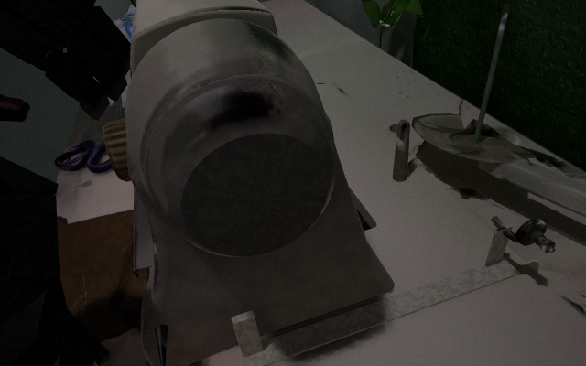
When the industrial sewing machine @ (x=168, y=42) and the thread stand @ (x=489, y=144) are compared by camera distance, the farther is the thread stand.
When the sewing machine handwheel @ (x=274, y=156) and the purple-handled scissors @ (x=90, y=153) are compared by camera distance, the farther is the purple-handled scissors.
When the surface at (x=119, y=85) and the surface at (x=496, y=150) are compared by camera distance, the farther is the surface at (x=119, y=85).
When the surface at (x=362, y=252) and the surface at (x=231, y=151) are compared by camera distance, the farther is the surface at (x=362, y=252).
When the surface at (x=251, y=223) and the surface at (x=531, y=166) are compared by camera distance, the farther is the surface at (x=531, y=166).
